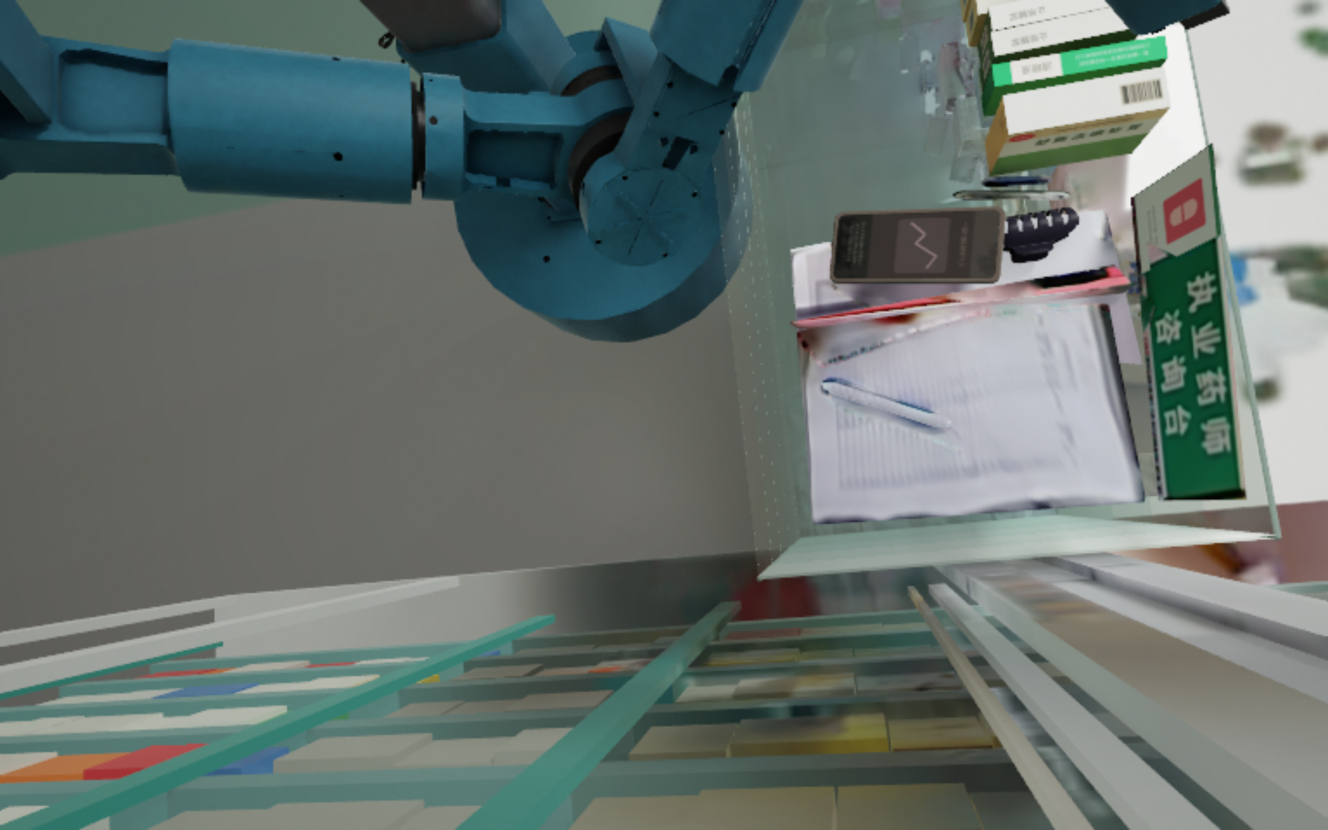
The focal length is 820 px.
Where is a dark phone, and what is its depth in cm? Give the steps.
Location: (979, 256)
Endpoints: (832, 244), (1002, 244)
Size in pixels = 1002 - 832 = 170 px
Real size: about 16.2 cm
Distance = focal length * real size / size in pixels = 820 * 16.2 / 170 = 78.1 cm
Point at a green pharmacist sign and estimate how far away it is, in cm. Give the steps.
Location: (1192, 360)
Endpoints: (1171, 171), (1202, 499)
Size in pixels = sqrt((1202 - 1171)^2 + (499 - 171)^2) = 329 px
Real size: about 29.3 cm
Distance = focal length * real size / size in pixels = 820 * 29.3 / 329 = 73.0 cm
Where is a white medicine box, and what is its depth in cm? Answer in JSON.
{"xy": [1045, 127], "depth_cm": 72.0}
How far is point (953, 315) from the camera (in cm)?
79.5
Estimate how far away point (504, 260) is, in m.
1.545
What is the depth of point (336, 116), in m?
0.451
